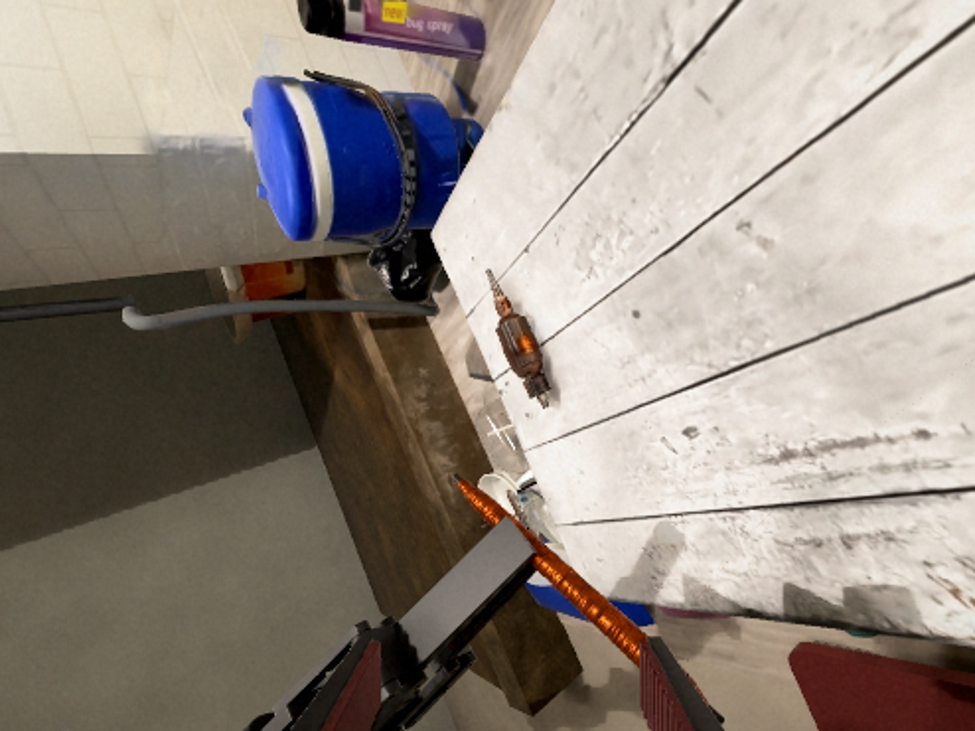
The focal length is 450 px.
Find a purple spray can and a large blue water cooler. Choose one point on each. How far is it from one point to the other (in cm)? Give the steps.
Purple spray can: at (458, 38), depth: about 76.0 cm
Large blue water cooler: at (344, 168), depth: about 69.2 cm
Gap in the image plane: about 30.3 cm
Depth gap = 76.0 - 69.2 = 6.8 cm
Distance = sqrt(gap in the image plane^2 + depth gap^2) = sqrt(30.3^2 + 6.8^2) = 31.1 cm
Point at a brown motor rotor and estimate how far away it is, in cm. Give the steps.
Pixel: (525, 366)
Edge pixels: (489, 268), (545, 408)
Size in the image = sqrt((545 - 489)^2 + (408 - 268)^2) = 151 px
Real size: about 15.0 cm
Depth = focal length * real size / size in the image = 450 * 15.0 / 151 = 44.7 cm
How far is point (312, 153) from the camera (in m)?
0.657
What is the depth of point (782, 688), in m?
0.690
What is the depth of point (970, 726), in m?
0.468
